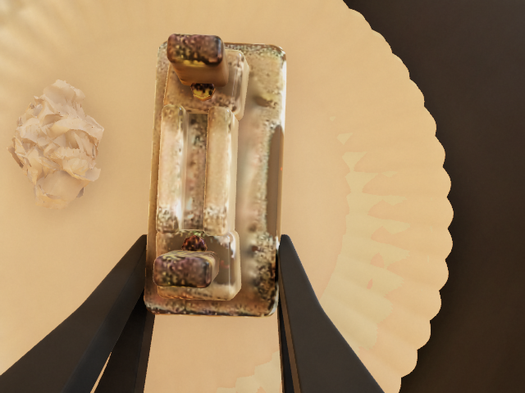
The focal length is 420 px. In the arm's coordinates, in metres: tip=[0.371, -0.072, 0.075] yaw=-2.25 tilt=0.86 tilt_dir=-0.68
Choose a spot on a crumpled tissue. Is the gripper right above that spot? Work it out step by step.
Crumpled tissue: pixel (44, 139)
Going straight down, the gripper lands at: (224, 242)
Gap right in the picture: about -0.055 m
Gap up in the picture: about 0.034 m
Picture right, in the arm's axes = (cos(yaw), sin(yaw)) = (cos(-2.25), sin(-2.25)) = (-0.628, -0.778)
Picture up, in the arm's axes = (-sin(yaw), cos(yaw)) = (0.778, -0.628)
Move = gap right * picture right + gap up * picture up = -0.055 * (-0.628, -0.778) + 0.034 * (0.778, -0.628) = (0.061, 0.021) m
New position = tip + move = (0.371, -0.072) + (0.061, 0.021) = (0.432, -0.051) m
Length of the move = sqrt(0.061^2 + 0.021^2) = 0.065 m
Lined up (within 0.02 m)? 0.065 >= 0.02, so no
